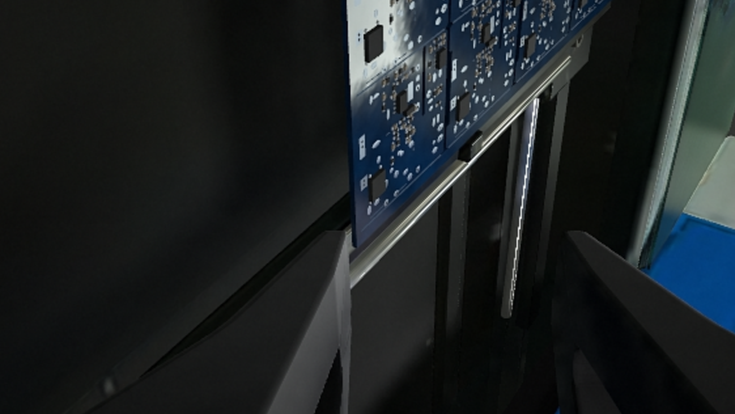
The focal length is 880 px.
Query: Going by depth from the camera, is the spot at pixel <544, 182> the nearer one relative to the spot at pixel <336, 332>?
A) No
B) Yes
Result: A)
Query: Going by depth from the camera, is the spot at pixel <406, 22> the nearer one relative to the spot at pixel <485, 83>?
A) Yes
B) No
Result: A)
Query: For this image, determine the depth of the spot at pixel <381, 4>.
A) 21.3cm
B) 34.5cm
C) 55.9cm
Result: A)
Query: Depth to the spot at pixel <368, 123>, please.
A) 10.7cm
B) 22.6cm
Result: B)
